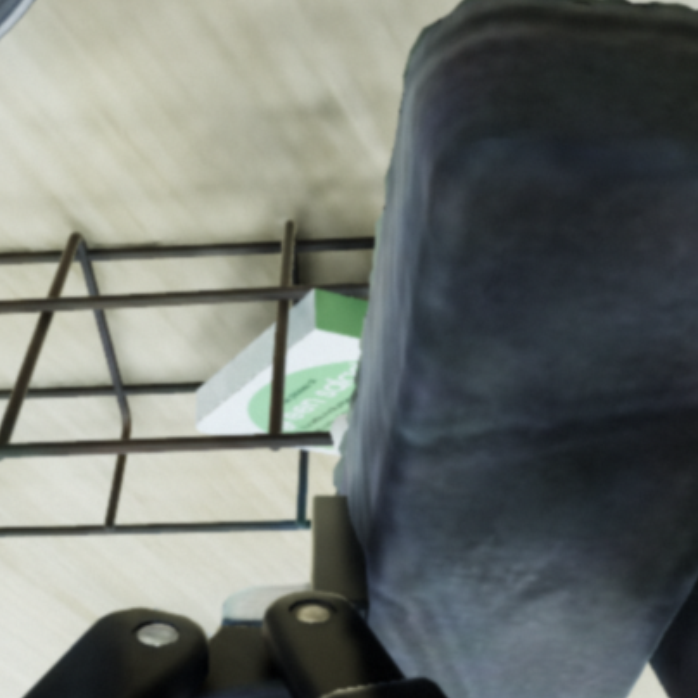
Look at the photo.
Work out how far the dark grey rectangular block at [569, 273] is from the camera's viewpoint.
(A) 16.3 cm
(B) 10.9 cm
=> (B) 10.9 cm
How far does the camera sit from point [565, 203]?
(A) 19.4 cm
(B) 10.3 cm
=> (B) 10.3 cm
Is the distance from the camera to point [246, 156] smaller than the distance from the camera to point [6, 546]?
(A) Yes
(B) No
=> (A) Yes
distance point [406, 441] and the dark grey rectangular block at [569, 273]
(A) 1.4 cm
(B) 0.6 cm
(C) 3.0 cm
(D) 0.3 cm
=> (C) 3.0 cm
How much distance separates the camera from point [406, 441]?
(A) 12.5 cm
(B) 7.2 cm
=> (A) 12.5 cm
